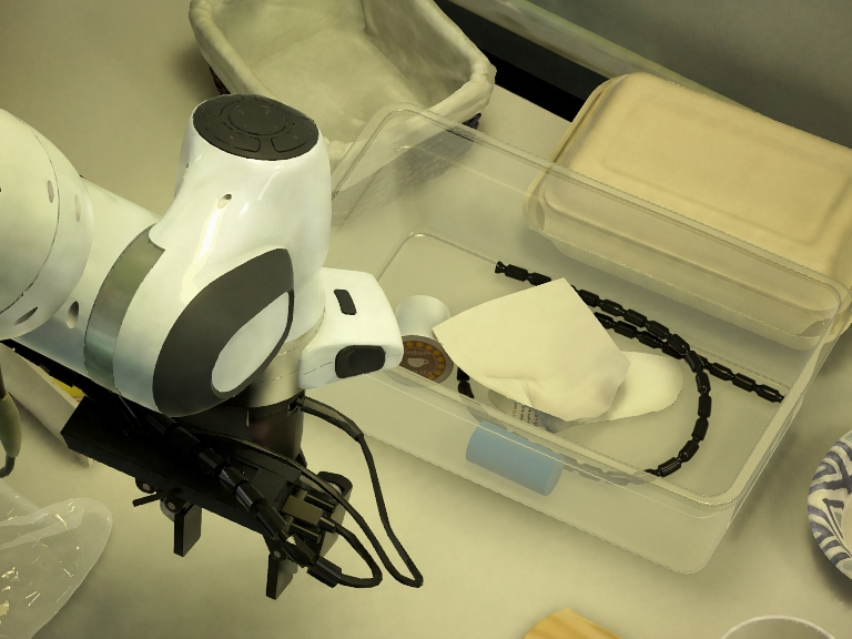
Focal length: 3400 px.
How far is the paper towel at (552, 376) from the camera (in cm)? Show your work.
Actual size ≈ 10.9 cm
Edge pixels: (493, 299), (587, 420)
Size in the image = √((587 - 493)² + (420 - 299)²) = 153 px
Depth = focal length · actual size / size in the image = 3400 · 10.9 / 153 = 242.2 cm
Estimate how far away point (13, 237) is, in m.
1.53
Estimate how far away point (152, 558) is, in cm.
221.5
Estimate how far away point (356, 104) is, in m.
2.43
